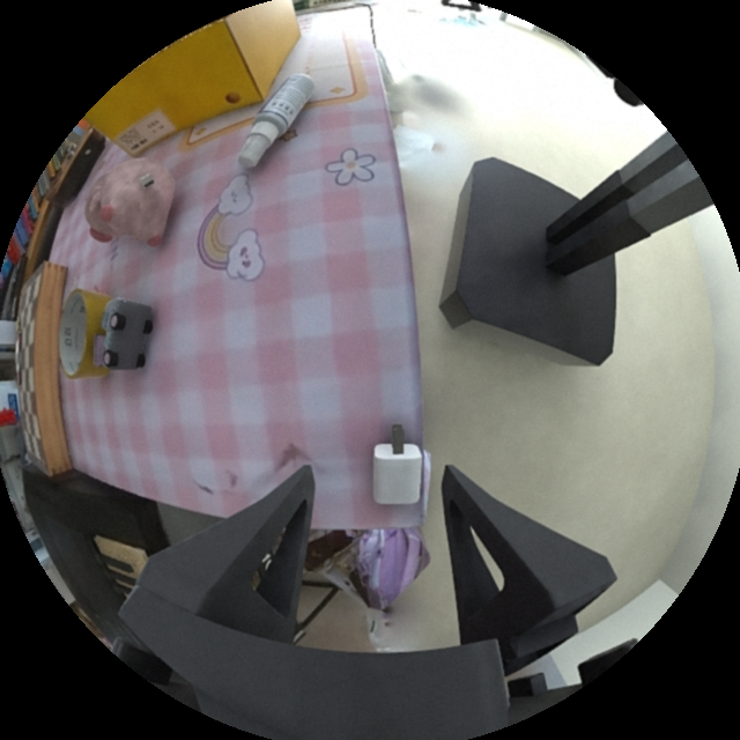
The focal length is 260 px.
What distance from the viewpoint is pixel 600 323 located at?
2.005 ft

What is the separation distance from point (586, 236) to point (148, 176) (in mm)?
761

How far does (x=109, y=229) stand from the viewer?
0.124 metres

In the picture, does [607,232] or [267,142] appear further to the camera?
[607,232]

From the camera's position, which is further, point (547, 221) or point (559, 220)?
point (547, 221)

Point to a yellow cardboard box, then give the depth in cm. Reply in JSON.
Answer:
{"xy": [260, 93], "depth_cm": 14.2}

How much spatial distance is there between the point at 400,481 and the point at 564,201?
1035mm

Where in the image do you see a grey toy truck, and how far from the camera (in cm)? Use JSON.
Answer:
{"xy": [118, 326], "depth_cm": 12.6}

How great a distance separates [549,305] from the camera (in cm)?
61.9

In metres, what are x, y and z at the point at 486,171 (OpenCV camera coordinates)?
(0.369, -0.630, 0.614)

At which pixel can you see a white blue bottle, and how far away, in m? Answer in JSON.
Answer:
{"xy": [278, 119], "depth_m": 0.131}

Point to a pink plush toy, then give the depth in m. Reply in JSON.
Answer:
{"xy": [145, 195], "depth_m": 0.113}

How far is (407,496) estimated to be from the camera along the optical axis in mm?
131

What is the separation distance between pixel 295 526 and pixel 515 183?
38.66 inches

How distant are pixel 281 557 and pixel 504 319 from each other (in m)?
0.703

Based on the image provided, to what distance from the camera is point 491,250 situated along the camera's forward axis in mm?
622

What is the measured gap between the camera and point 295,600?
67 millimetres

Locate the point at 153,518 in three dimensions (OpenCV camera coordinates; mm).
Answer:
(-238, 163, 187)

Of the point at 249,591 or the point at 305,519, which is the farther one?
the point at 305,519

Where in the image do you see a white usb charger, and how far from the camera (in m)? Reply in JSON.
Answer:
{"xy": [397, 486], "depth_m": 0.131}

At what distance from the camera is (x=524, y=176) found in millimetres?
608

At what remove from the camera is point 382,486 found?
0.131 meters
